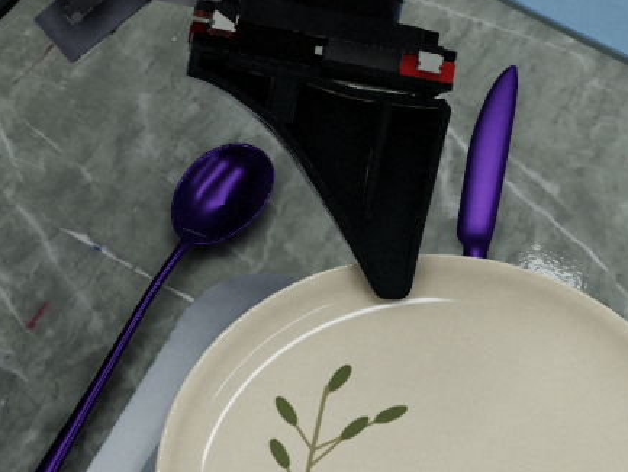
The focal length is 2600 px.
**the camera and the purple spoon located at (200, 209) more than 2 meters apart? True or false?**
False.

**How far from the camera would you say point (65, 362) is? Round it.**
About 1.2 meters.

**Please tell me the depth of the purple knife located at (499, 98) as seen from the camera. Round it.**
About 1.3 meters.

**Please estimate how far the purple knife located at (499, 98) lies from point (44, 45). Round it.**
About 0.2 meters.

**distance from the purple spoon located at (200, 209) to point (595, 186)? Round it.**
About 0.2 meters.

